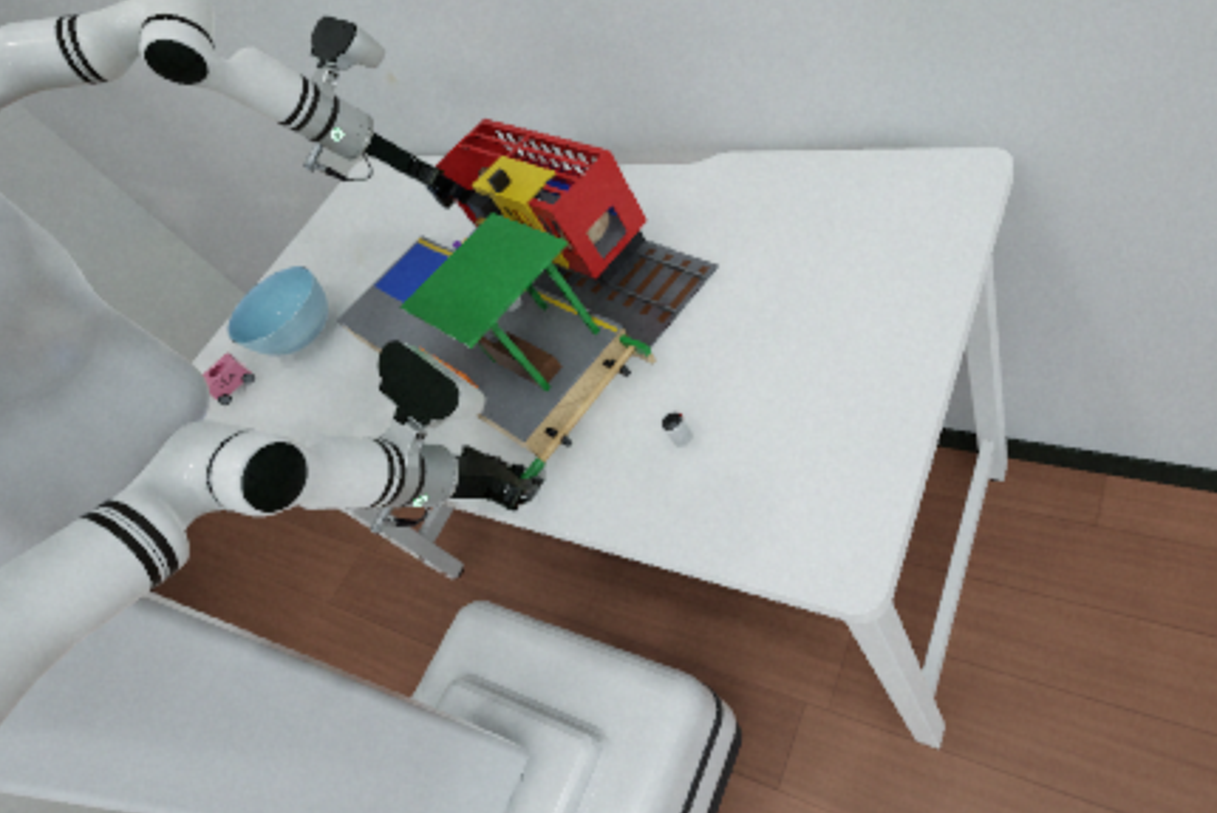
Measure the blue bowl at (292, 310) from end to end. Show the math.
True size ≈ 15.3 cm
Edges: (231, 339), (324, 292)
Size in pixels = √((324 − 231)² + (339 − 292)²) = 104 px
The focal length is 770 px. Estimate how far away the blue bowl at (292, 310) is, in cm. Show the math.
Distance = focal length × true size ÷ size in pixels = 770 × 15.3 ÷ 104 = 113.3 cm
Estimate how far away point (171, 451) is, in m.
0.516
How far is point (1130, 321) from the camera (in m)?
1.089
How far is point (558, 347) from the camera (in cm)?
92.9
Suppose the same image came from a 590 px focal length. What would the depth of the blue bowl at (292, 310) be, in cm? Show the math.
Distance = focal length × true size ÷ size in pixels = 590 × 15.3 ÷ 104 = 86.8 cm
